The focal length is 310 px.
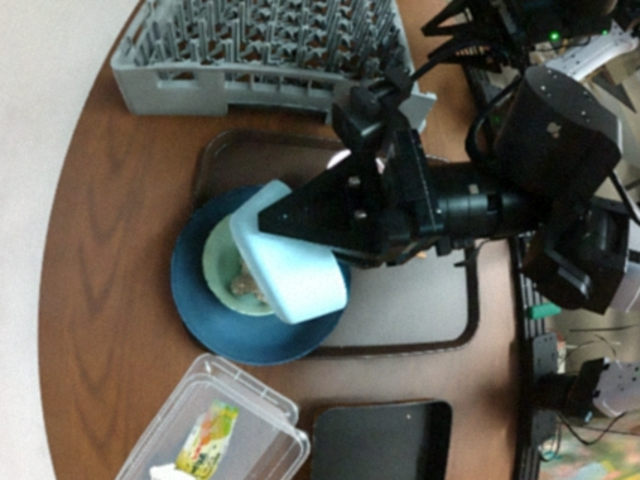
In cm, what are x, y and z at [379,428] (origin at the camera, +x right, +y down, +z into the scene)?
(7.7, 25.4, 35.8)

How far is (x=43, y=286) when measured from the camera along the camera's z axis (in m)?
0.313

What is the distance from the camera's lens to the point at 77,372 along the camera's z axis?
29.9 centimetres

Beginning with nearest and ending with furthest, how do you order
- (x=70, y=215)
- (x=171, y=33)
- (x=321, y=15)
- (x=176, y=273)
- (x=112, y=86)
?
(x=176, y=273), (x=70, y=215), (x=171, y=33), (x=112, y=86), (x=321, y=15)

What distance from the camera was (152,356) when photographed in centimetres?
33.0

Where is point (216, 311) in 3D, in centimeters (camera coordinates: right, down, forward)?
(-12.4, 8.6, 35.3)

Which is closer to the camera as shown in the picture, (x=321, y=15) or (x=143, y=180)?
(x=143, y=180)

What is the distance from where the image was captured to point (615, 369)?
237 mm

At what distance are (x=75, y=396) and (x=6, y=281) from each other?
0.173 meters

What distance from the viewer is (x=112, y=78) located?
406 mm

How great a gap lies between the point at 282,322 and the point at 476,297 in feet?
0.927

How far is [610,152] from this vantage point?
0.344ft

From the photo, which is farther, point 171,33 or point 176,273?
point 171,33

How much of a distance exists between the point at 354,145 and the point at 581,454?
1.721m

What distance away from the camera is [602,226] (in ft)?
0.503

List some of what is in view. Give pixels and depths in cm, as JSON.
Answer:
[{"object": "yellow green snack wrapper", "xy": [208, 440], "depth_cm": 30.7}, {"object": "grey dishwasher rack", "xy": [169, 96], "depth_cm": 37.2}, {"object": "light blue bowl", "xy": [279, 264], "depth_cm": 19.8}]

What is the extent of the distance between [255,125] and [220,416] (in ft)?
1.310

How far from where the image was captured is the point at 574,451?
2.883 ft
